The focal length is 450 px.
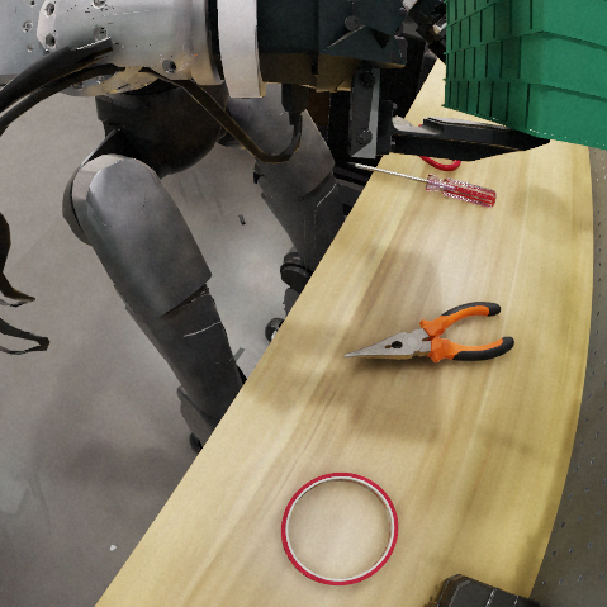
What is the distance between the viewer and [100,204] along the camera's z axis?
1.265 feet

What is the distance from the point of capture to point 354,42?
126 millimetres

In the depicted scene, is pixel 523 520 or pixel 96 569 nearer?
pixel 523 520

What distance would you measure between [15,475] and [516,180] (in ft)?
3.67

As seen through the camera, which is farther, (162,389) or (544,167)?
(162,389)

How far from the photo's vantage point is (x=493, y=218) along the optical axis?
1.638 ft

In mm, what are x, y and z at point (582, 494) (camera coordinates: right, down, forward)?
(225, 150, 293)

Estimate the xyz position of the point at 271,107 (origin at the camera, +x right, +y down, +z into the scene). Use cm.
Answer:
(-3.4, -23.8, 51.5)

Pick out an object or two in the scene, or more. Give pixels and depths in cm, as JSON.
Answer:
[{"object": "green bin", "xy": [521, 69], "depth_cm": 13.3}, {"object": "red handled screwdriver", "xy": [456, 188], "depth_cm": 49.5}, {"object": "red tape roll", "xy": [382, 497], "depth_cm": 31.4}]

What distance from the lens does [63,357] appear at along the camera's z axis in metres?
1.01

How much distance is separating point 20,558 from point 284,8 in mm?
1064

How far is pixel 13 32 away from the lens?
0.397 feet

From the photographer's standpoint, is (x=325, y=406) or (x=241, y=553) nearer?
(x=241, y=553)

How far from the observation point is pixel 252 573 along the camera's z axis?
28.7 centimetres

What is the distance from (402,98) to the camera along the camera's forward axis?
44.13 inches

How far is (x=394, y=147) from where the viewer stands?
15.5 cm

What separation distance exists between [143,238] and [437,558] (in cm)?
37.8

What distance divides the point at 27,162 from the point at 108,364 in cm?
98.4
